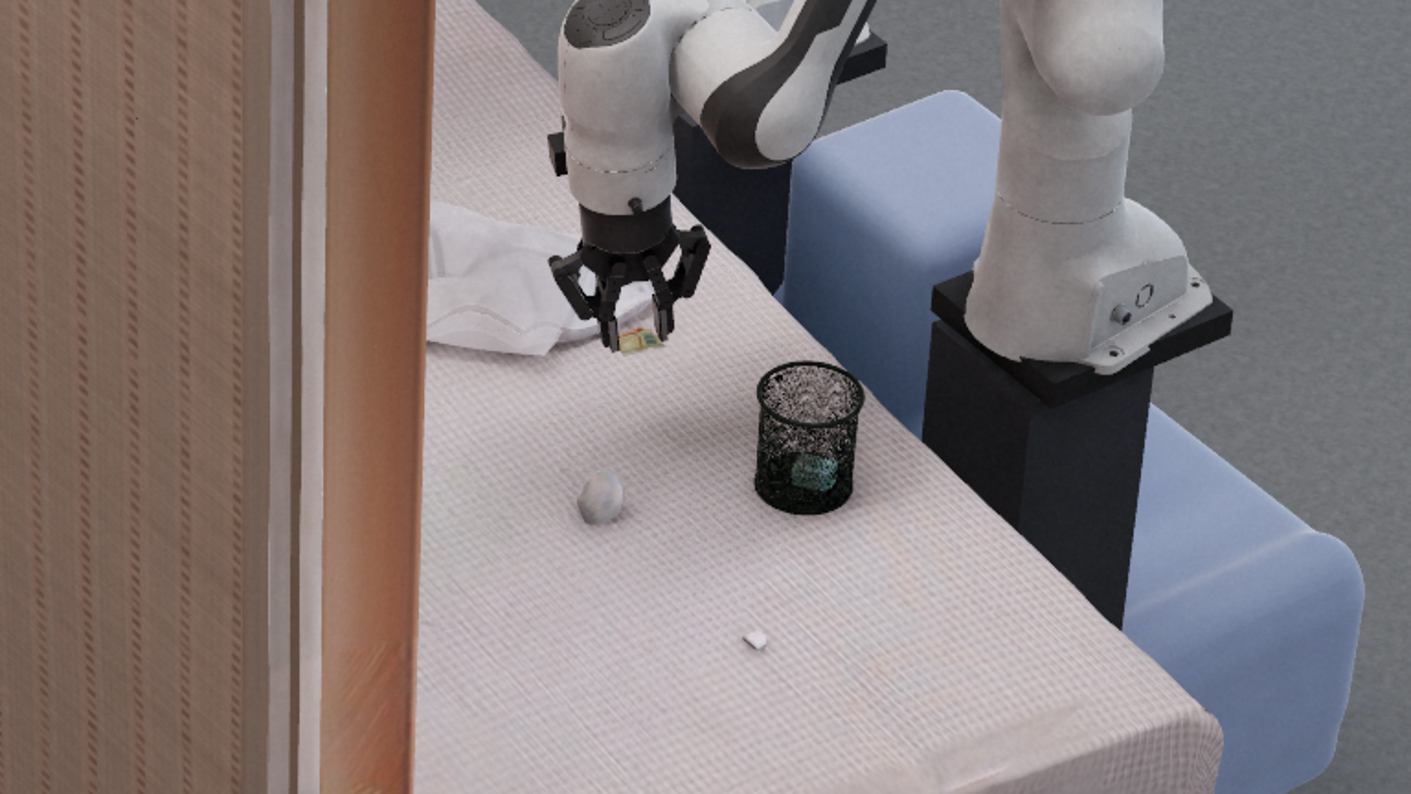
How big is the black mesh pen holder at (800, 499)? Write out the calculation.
True size ≈ 13.1 cm
Edges: (806, 516), (812, 360)
Size in the image = √((812 - 806)² + (516 - 360)²) = 156 px
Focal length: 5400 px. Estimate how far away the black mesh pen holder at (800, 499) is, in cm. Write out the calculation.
Distance = focal length · true size / size in the image = 5400 · 13.1 / 156 = 453.5 cm
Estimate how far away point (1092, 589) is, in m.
4.855
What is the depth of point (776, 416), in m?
4.460
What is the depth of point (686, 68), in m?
4.295
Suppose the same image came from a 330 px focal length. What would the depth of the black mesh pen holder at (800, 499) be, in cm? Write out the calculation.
Distance = focal length · true size / size in the image = 330 · 13.1 / 156 = 27.7 cm
